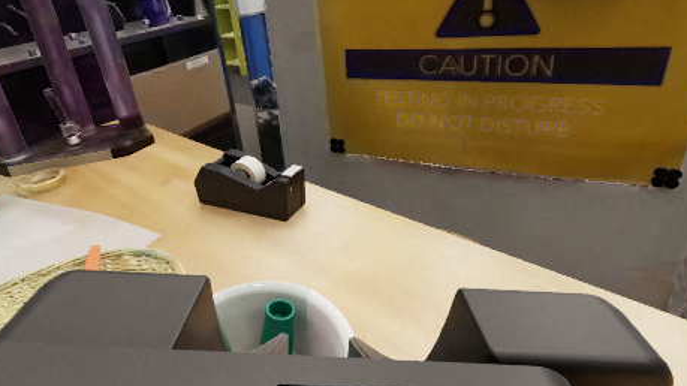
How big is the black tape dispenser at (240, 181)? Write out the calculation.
Actual span ≈ 14.0 cm
Edges: (197, 172), (305, 195)
Span in the image = √((305 − 197)² + (195 − 172)²) = 110 px
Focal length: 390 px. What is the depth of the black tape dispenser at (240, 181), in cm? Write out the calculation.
Distance from the camera = focal length × actual span / span in the image = 390 × 14.0 / 110 = 49.6 cm
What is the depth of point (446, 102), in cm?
109.1
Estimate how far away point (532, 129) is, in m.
1.024
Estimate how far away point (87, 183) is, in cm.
61.1
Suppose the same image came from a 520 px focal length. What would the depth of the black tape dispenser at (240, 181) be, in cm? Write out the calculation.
Distance from the camera = focal length × actual span / span in the image = 520 × 14.0 / 110 = 66.2 cm
